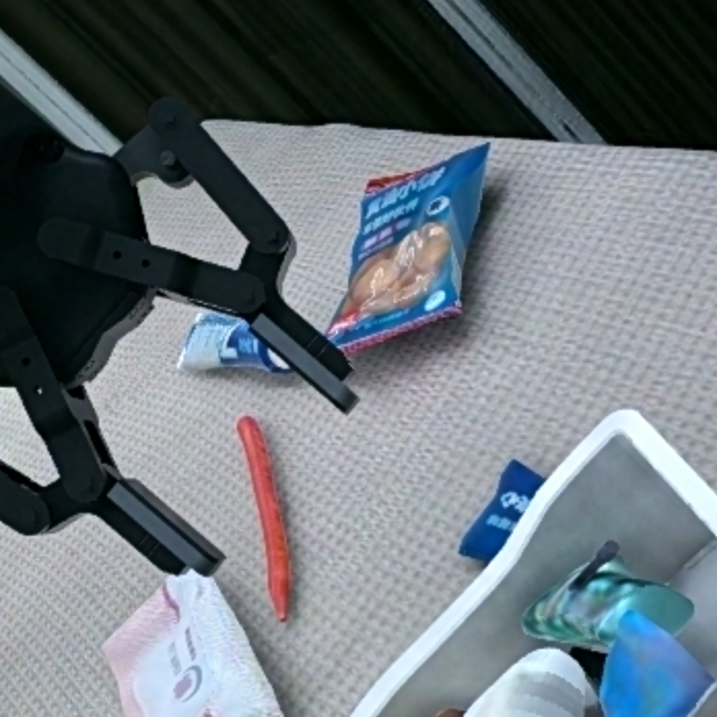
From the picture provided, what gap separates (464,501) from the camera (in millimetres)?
831

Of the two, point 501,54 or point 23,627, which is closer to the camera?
point 23,627

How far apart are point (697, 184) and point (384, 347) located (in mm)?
231

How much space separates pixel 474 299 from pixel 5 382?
53.2cm

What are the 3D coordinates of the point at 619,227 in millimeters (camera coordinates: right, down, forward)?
(155, -78, 894)

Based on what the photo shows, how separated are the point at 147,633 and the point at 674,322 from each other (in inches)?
14.61

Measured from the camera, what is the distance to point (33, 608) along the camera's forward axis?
107.6 cm

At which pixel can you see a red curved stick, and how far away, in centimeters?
(248, 429), 100.7 centimeters

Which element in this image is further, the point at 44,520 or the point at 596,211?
the point at 596,211

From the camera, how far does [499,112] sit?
67.51 inches

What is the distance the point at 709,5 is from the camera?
4.648ft

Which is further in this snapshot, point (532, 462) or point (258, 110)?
point (258, 110)

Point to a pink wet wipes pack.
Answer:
(190, 631)

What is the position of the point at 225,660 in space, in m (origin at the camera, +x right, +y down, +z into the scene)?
(-0.074, 0.168, 0.835)

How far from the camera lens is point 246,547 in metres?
0.95

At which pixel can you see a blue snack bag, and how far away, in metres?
(431, 258), 0.942 metres

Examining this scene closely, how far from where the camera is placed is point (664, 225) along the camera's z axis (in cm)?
86.7

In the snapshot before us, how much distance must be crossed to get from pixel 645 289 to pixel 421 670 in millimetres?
456

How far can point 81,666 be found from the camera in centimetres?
98.6

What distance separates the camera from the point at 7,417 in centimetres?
132.1
